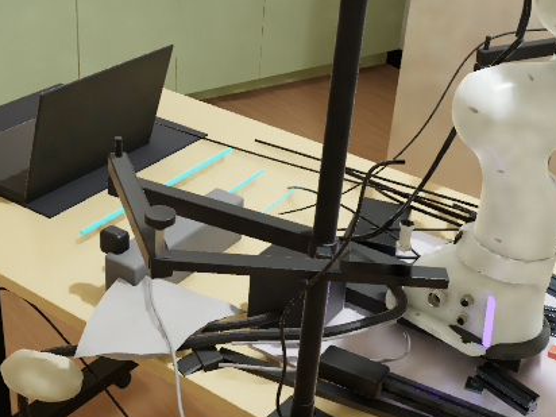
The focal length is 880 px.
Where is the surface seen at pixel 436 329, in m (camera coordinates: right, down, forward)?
(0.219, 0.168, 1.223)

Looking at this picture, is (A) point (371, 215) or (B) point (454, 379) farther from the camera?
(A) point (371, 215)

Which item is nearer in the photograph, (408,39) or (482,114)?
(482,114)

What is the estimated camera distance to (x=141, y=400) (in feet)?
7.50

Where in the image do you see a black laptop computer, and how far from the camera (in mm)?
(127, 97), 1626 mm

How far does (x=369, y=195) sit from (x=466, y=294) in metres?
0.51

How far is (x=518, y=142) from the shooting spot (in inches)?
41.40

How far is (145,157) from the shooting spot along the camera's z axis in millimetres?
1736

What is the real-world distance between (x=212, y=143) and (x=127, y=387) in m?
0.83

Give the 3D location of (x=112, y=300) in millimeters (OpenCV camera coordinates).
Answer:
(-235, 130, 1242)

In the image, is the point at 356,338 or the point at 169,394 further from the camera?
the point at 169,394

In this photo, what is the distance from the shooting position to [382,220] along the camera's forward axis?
149.9 cm

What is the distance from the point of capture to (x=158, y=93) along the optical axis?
171.3 cm

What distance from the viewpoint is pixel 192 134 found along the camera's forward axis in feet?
6.04

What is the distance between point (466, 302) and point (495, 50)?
0.51 meters

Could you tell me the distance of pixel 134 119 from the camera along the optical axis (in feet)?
5.54

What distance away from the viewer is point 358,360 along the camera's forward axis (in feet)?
3.87

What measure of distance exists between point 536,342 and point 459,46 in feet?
4.55
